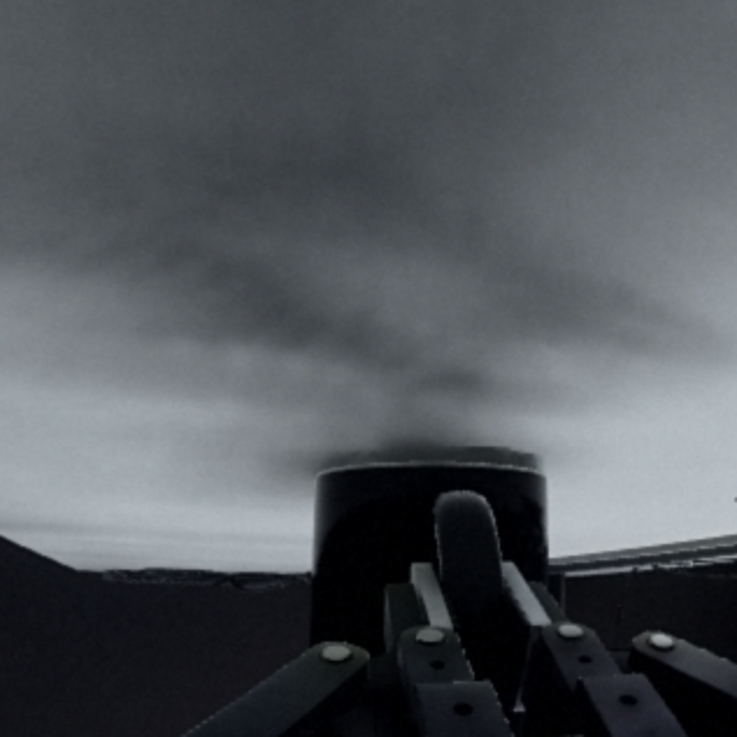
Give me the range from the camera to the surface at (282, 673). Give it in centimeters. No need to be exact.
~10 cm

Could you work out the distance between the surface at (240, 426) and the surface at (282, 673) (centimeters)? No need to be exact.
~8 cm

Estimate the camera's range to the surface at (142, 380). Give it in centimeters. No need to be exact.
~13 cm

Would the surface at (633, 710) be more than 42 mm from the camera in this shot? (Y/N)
Y

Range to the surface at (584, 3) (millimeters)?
~46 mm

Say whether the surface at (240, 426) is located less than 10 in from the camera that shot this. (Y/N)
Y

